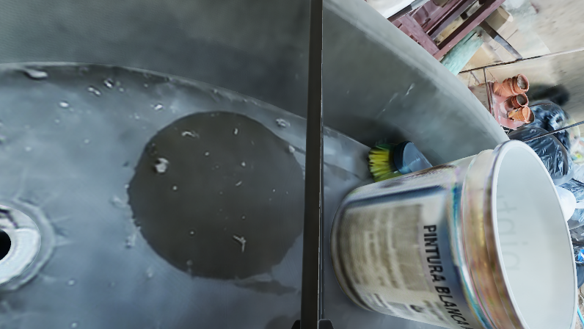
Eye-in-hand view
Please report the distance between the lens and the white plastic bucket at 484,244. Round it. -> 19 cm
Am I right that the terracotta pots at 511,84 is closer to the camera than the spot at pixel 378,164, or not? True or false? -> false
For this image, determine the depth of the spot at pixel 512,222. Round it. -> 31 cm
I'd like the distance from the camera to the spot at pixel 508,242. Round it. -> 31 cm
How far into the scene is the spot at pixel 463,292, counting from the camera? Round it. -> 21 cm
Work out how far the spot at pixel 502,224 is from the camera's viewpoint. Round it. -> 32 cm
Does the camera see the spot at pixel 519,321 at a greater distance than the spot at pixel 343,201? True or false? -> false
